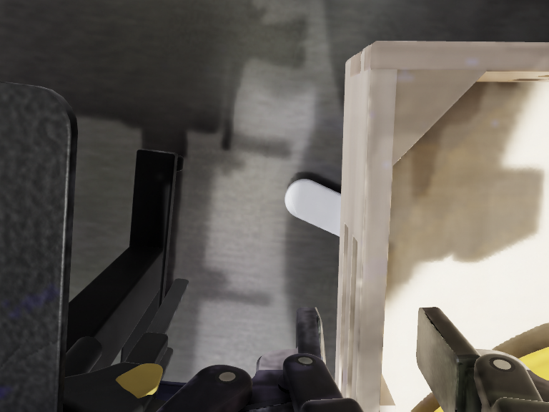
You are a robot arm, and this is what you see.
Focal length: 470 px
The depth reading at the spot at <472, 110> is 19.7 centimetres.
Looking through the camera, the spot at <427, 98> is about 14.9 centimetres away.
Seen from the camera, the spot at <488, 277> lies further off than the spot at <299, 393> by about 10.6 centimetres.
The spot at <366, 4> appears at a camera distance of 89.5 centimetres.
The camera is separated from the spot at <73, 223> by 97.3 centimetres.
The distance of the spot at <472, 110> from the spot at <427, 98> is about 5.9 centimetres.
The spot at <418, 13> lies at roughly 89.9 centimetres from the camera.
